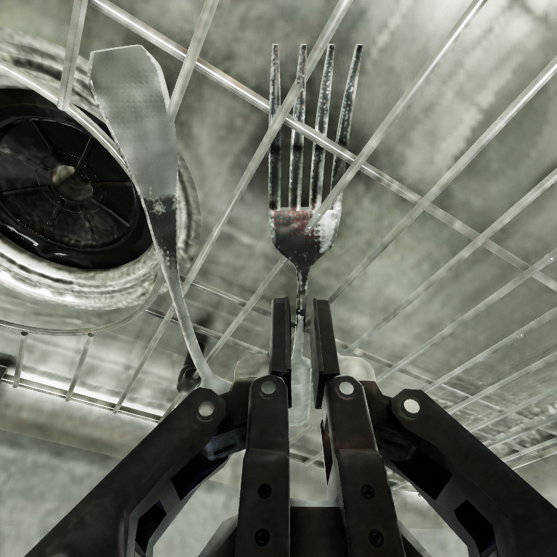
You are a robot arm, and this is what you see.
Looking at the spot at pixel (513, 422) and the fork located at (299, 216), what sits nearer the lens is the fork located at (299, 216).
The range from the camera to the sink grid located at (347, 156) is four inches.
The distance from the camera to the spot at pixel (43, 362) minus the distance to the spot at pixel (535, 535) comes out to five inches.
The estimated depth of the spot at pixel (167, 212) from the camera is five inches.
The Euclidean distance from the spot at pixel (535, 535) to the spot at pixel (101, 290) measures eight inches.
The sink grid located at (347, 156) and the fork located at (299, 216) are one inch apart.
